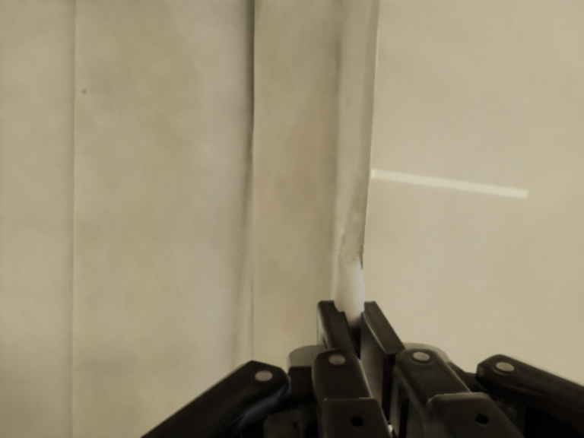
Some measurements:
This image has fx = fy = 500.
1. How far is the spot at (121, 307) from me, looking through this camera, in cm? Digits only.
25.0
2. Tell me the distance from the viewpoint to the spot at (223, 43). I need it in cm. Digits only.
22.5
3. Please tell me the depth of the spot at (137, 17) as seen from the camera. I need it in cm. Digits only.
22.0
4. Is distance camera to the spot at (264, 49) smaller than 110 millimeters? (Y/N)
N
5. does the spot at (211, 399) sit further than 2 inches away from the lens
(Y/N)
Y
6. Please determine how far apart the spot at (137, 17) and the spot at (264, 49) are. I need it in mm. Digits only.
59
